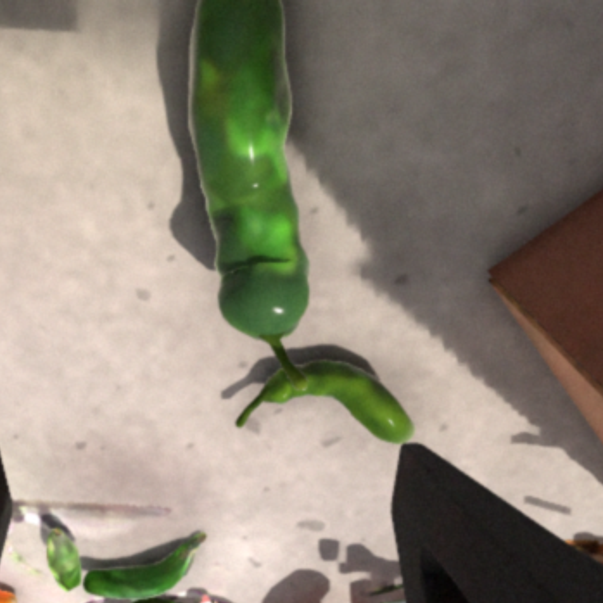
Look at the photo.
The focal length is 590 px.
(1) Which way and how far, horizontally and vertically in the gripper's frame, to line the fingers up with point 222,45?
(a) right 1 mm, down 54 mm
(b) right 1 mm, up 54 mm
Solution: (b)
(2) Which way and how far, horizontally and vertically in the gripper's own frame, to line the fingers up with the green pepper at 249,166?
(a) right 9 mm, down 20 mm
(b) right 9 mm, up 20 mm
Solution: (b)
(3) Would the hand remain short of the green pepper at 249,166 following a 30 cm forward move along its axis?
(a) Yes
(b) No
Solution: (b)
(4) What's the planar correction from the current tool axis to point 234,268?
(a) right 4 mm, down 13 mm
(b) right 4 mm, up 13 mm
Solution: (a)
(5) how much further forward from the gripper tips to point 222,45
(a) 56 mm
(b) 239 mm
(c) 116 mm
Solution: (c)
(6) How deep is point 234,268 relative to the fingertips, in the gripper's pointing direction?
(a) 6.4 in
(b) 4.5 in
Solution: (b)
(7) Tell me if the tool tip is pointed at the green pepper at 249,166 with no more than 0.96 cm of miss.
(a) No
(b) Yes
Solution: (a)
